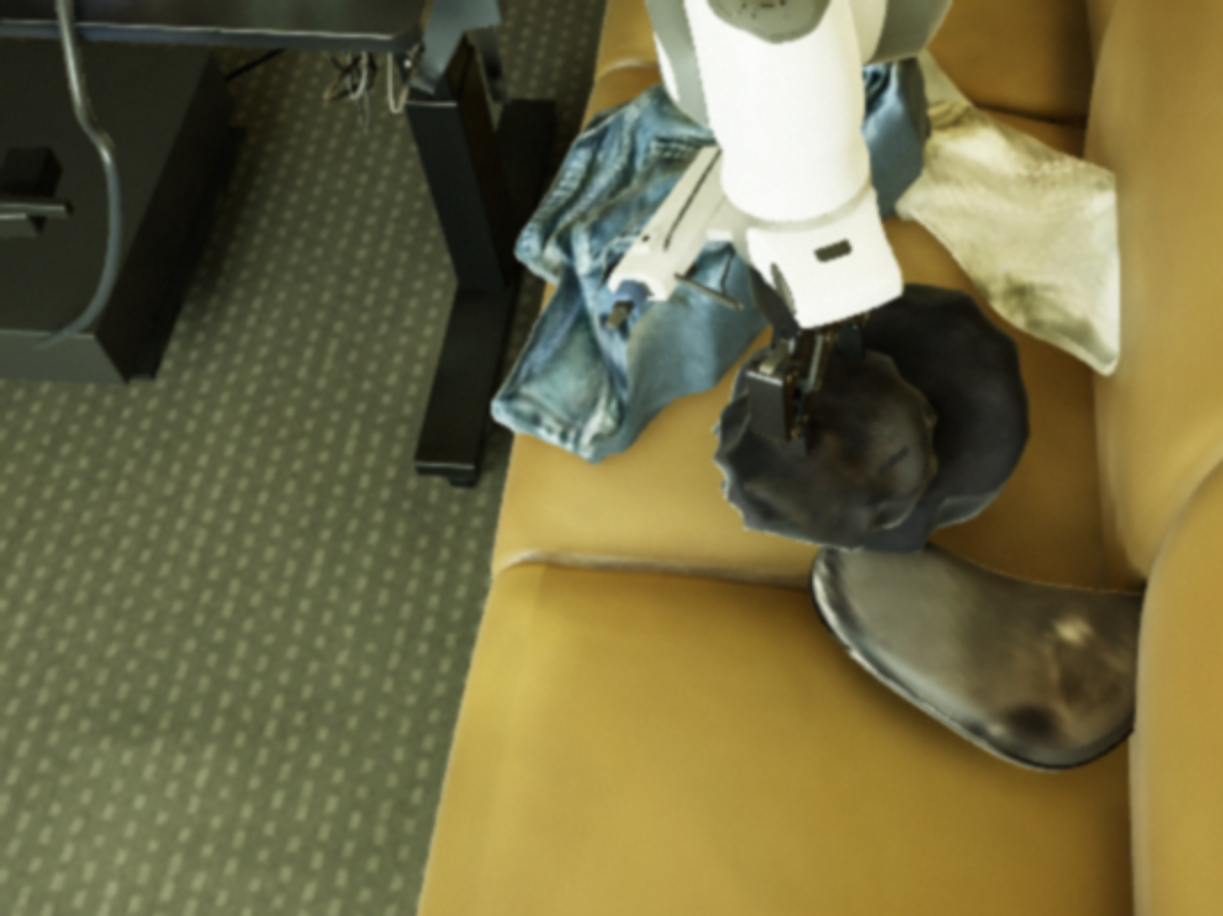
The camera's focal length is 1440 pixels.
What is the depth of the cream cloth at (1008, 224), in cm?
124.6
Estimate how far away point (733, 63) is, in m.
0.75
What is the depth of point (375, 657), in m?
1.59
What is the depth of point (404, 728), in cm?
154.3
